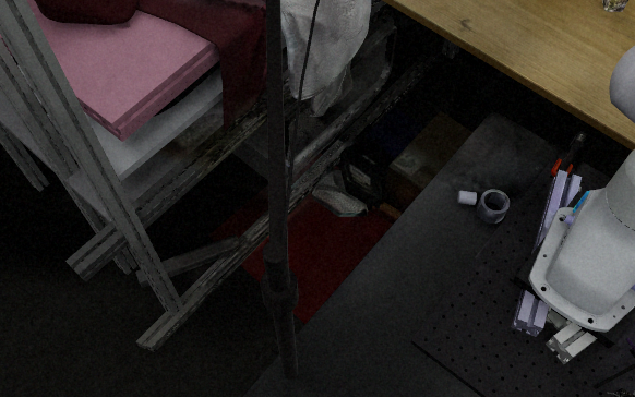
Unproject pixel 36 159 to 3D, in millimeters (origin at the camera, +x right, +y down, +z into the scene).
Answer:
(-909, -125, 2038)

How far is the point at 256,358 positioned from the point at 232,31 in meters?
0.931

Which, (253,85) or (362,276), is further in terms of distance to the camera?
(253,85)

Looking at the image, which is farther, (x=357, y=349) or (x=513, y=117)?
(x=513, y=117)

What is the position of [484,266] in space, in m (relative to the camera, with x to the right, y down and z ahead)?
(0.282, 0.115, 1.070)

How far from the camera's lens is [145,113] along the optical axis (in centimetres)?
110.4

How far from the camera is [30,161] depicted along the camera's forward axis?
1.869 m

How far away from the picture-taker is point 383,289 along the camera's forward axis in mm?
1063

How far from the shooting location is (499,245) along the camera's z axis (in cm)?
109.0

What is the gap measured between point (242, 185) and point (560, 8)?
1054 millimetres

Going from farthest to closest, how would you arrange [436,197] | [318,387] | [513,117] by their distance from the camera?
1. [513,117]
2. [436,197]
3. [318,387]

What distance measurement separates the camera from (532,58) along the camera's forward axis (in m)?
1.261

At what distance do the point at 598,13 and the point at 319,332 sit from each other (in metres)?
0.884

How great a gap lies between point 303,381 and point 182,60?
591 millimetres

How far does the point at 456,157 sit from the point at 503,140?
10.3 cm

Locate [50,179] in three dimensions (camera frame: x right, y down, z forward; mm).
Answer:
(-847, -61, 2000)

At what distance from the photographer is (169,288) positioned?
1.600m

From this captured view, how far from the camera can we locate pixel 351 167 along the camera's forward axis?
6.255ft

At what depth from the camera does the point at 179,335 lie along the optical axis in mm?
1747

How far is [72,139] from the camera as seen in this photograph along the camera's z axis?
1.003 metres

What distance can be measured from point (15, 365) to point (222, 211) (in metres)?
0.712

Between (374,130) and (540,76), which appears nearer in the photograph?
(540,76)

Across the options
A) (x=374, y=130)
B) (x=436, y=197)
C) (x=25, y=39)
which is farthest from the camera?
(x=374, y=130)
